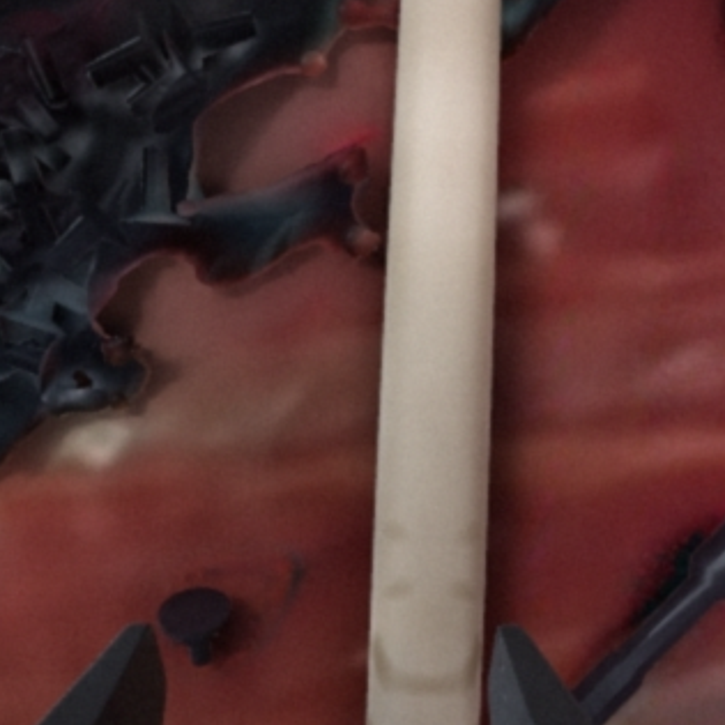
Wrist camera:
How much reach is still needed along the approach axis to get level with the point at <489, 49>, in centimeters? 7.3
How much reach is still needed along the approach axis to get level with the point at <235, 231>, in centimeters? 7.1
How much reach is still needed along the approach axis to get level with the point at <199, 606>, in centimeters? 3.2
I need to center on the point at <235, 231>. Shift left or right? left
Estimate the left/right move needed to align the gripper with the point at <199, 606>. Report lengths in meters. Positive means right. -0.026
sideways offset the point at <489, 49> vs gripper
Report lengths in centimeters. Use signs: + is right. +2.6
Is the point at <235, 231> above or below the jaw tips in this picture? above
